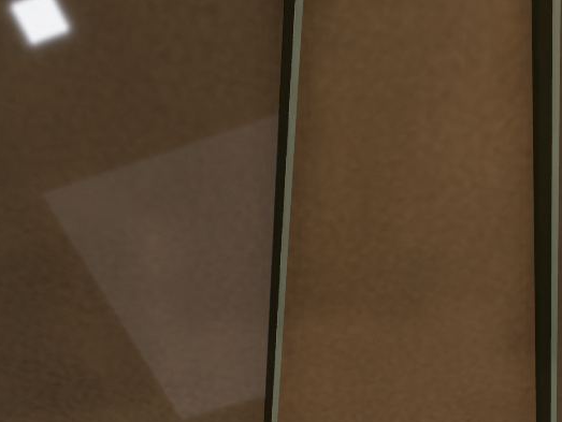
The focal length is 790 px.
> How far is the point at (x=544, y=161) from me, looking through this camera, in millimeters?
89
> Give me the range from the camera to the point at (x=556, y=47). I need it in millimeters.
82
> How much is the distance from the point at (x=556, y=47) to the point at (x=544, y=161), in millimeters?
13
> Quick one: depth of the point at (x=551, y=67), in millimeters?
83
> How far from the camera would you say the point at (x=553, y=410) is, in millimeters?
109
> What depth does the camera see the point at (x=556, y=46) at, in millimeters?
82
> Not the pixel distance, the real one: how far is the point at (x=548, y=322) from the point at (x=551, y=67), in millimeters?
35
> From this vantage point, how far off is the point at (x=548, y=413), in millimeters?
110
